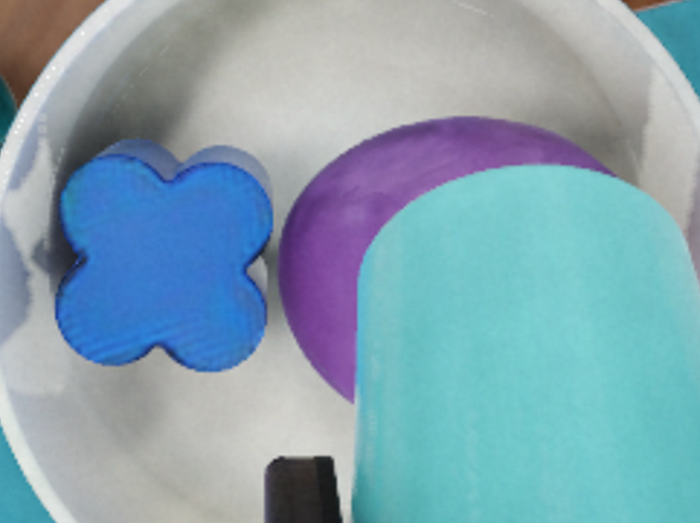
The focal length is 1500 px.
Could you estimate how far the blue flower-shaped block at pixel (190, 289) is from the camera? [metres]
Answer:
0.258
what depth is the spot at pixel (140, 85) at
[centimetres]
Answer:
29.1
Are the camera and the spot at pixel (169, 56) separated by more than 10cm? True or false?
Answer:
True
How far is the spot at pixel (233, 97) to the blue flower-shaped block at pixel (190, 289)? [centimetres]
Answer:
5.0
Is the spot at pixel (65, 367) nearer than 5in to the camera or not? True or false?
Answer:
False
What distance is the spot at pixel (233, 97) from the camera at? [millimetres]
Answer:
292
